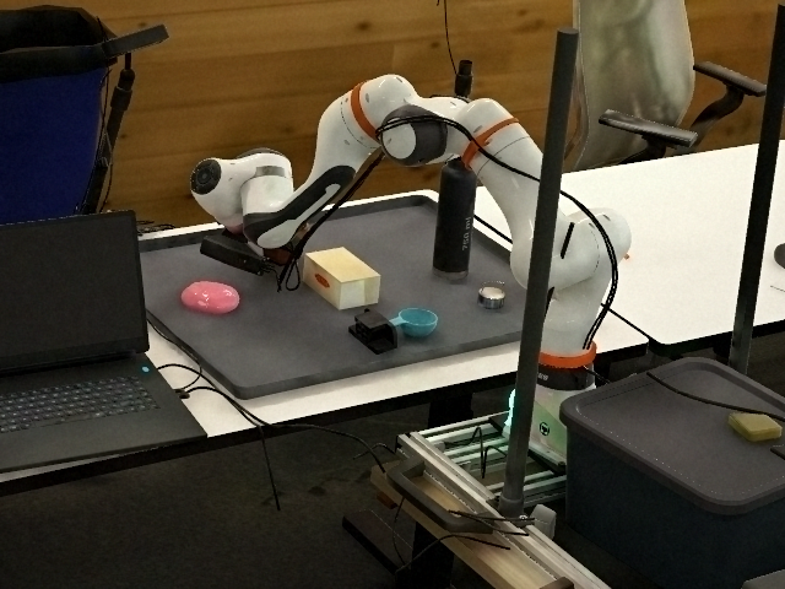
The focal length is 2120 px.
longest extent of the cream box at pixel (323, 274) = 0.5 feet
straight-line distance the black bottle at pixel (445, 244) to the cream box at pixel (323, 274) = 0.9 feet
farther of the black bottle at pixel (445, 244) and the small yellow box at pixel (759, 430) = the black bottle
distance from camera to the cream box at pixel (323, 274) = 13.1 feet
